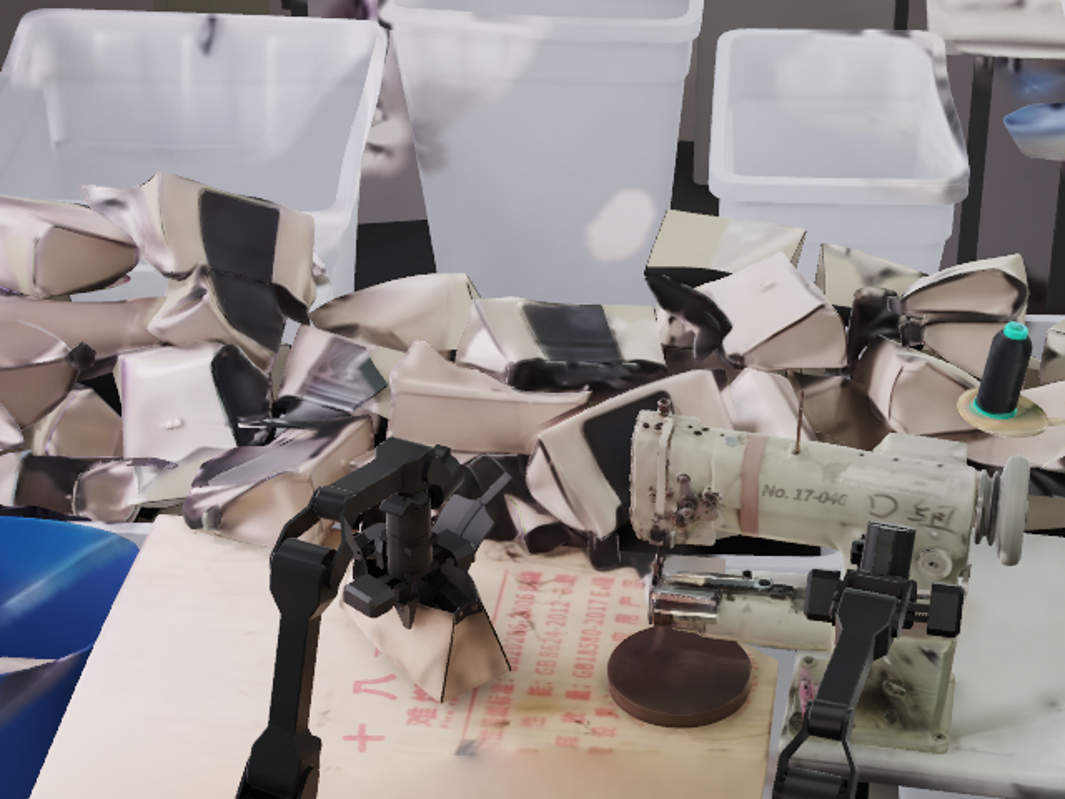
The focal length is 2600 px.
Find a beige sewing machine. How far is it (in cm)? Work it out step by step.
Position in the image: (936, 478)
Edges: (630, 501), (970, 540)
Apparent size = sqrt((970 - 630)**2 + (540 - 501)**2) = 342 px
Actual size ~ 43.0 cm
Distance = focal length * actual size / apparent size = 2600 * 43.0 / 342 = 326.9 cm
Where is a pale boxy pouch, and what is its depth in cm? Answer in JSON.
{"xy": [759, 312], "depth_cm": 391.0}
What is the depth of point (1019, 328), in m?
3.494
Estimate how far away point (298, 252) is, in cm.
420.1
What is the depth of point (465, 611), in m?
3.377
